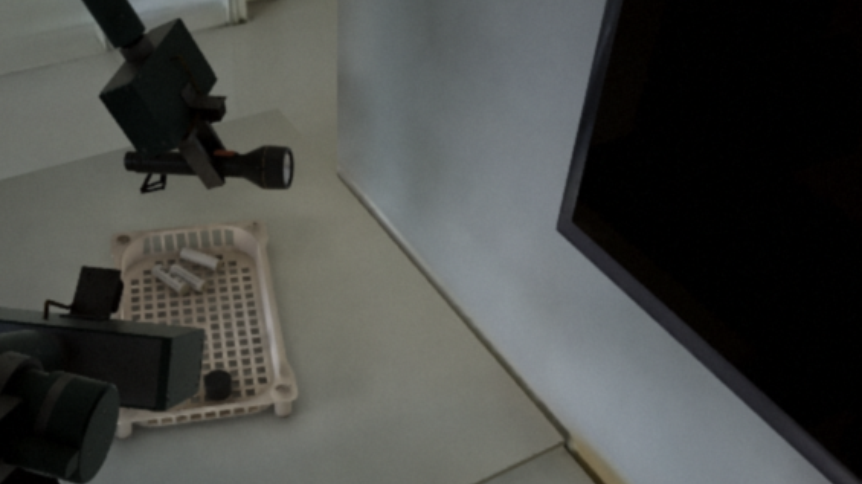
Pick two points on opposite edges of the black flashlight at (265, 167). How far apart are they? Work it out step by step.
Physical size ~ 8.7 cm
Opposite edges: (218, 167), (294, 167)
Apparent size = 294 - 218 = 76 px
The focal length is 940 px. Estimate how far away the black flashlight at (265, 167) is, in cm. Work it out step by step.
Distance from the camera = focal length * physical size / apparent size = 940 * 8.7 / 76 = 107.6 cm
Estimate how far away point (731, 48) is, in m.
0.49
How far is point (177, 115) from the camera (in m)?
1.00
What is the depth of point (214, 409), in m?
0.90
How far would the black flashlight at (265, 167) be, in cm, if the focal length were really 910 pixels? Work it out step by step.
Distance from the camera = focal length * physical size / apparent size = 910 * 8.7 / 76 = 104.2 cm
